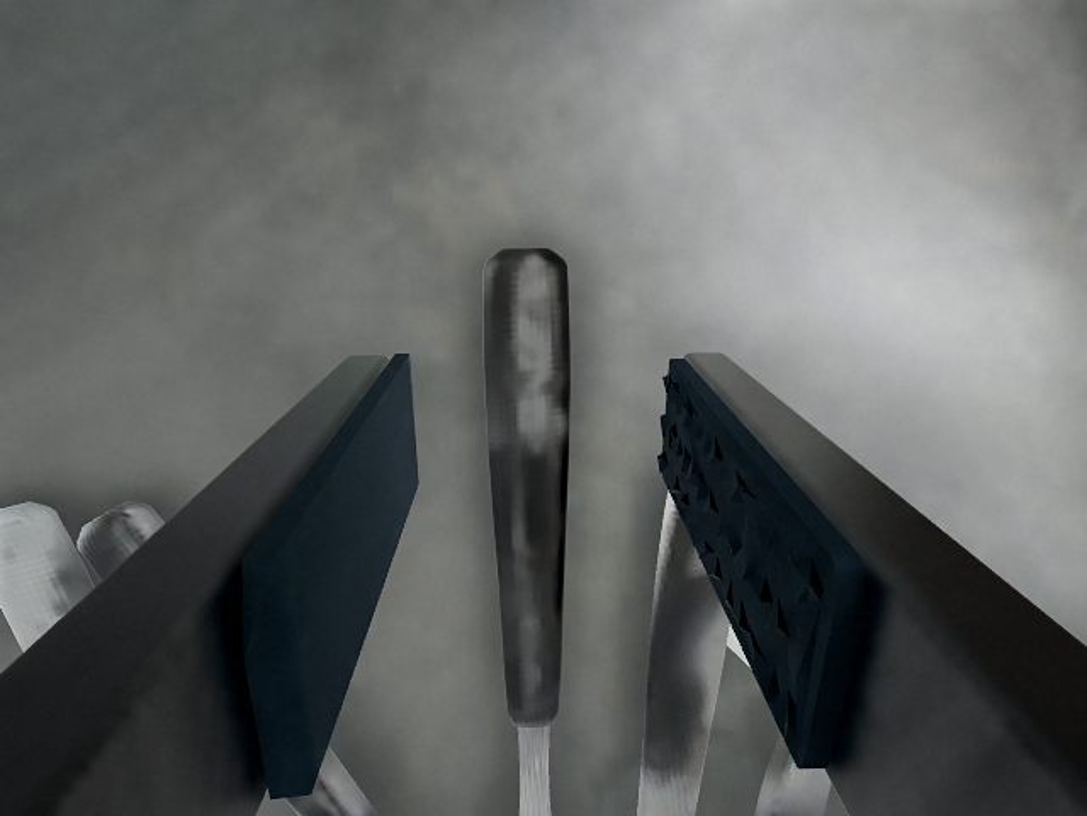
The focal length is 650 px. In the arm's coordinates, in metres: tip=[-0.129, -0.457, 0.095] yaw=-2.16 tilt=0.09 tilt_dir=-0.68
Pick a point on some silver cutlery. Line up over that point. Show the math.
Silver cutlery: pixel (512, 289)
Spot straight below the gripper: (533, 381)
Error right in the image ≈ -0.004 m
Error up in the image ≈ 0.017 m
Image right, in the arm's axes = (cos(yaw), sin(yaw)) = (cos(-2.16), sin(-2.16)) = (-0.556, -0.831)
Image up, in the arm's axes = (-sin(yaw), cos(yaw)) = (0.831, -0.556)
Move = error right · image right + error up · image up = -0.004 · (-0.556, -0.831) + 0.017 · (0.831, -0.556) = (0.016, -0.006) m
Goal = tip + move = (-0.129, -0.457) + (0.016, -0.006) = (-0.113, -0.463) m
Distance to move = √(0.016² + (-0.006)²) = 0.017 m
Lined up before moving (within 0.02 m)? 0.017 < 0.02, so yes
